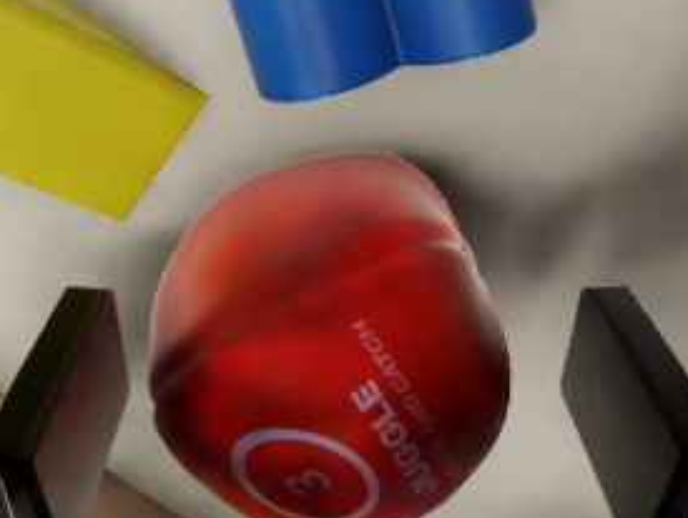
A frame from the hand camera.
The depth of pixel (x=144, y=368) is 13.9 centimetres.
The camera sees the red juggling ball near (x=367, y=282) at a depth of 8.1 centimetres.
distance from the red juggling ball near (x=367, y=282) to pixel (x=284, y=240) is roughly 1.5 centimetres
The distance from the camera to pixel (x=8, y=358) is 13.8 centimetres.
